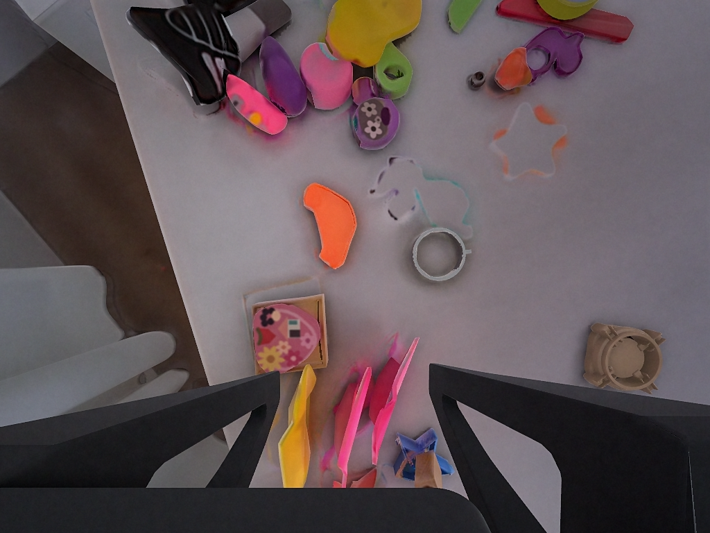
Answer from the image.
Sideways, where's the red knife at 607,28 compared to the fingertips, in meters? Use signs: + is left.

-0.200

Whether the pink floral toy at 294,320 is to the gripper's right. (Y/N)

N

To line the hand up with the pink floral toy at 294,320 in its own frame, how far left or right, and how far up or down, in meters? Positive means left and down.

[0.045, -0.011]

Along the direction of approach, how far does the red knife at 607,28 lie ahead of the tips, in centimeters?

7.5

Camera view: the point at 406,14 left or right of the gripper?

right

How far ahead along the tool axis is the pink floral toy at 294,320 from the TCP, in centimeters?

6.0

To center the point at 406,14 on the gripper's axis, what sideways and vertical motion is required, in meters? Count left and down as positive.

[-0.039, -0.239]

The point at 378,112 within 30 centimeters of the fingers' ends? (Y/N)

Y

